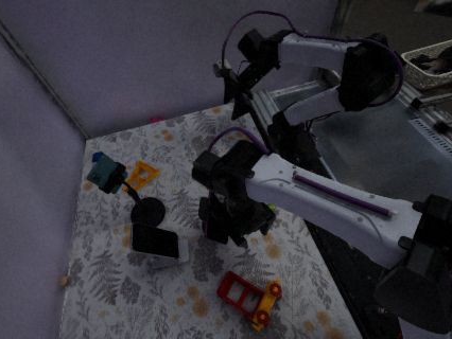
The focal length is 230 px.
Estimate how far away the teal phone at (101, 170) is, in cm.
52.1
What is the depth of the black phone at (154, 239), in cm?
57.5
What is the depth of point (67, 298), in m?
0.652
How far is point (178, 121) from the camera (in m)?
0.997
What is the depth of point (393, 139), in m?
0.778
